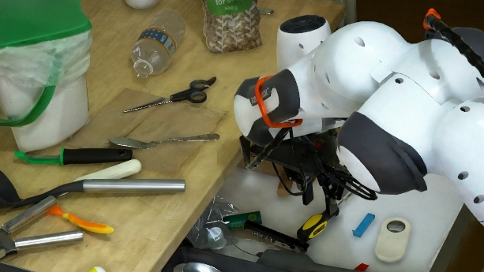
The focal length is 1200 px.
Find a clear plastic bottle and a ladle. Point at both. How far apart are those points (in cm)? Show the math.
Clear plastic bottle: pixel (155, 47), depth: about 206.4 cm
Ladle: pixel (1, 191), depth: about 190.4 cm
Offset in the image plane: about 34.4 cm
Depth offset = 206.4 - 190.4 = 16.0 cm
Distance = sqrt(offset in the image plane^2 + depth offset^2) = sqrt(34.4^2 + 16.0^2) = 37.9 cm
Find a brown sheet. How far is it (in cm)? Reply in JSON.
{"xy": [160, 127], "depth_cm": 198.6}
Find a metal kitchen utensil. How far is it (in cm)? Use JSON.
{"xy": [3, 251], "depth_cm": 175.3}
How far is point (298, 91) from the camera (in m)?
1.520
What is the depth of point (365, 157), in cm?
130.6
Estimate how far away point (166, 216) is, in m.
1.818
